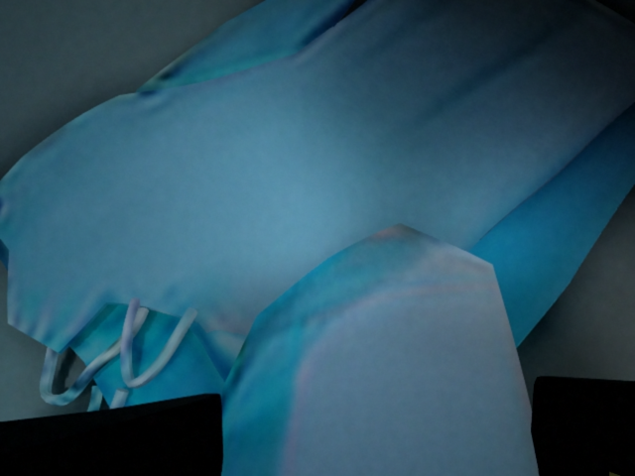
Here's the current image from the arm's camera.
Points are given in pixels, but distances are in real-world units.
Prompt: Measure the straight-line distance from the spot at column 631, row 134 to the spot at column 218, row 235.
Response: That's roughly 12.8cm.

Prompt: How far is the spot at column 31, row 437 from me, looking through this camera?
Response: Maybe 4.9cm.

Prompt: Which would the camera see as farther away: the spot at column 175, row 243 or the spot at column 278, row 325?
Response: The spot at column 175, row 243 is deeper.

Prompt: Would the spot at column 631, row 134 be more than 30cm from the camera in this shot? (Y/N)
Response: N.

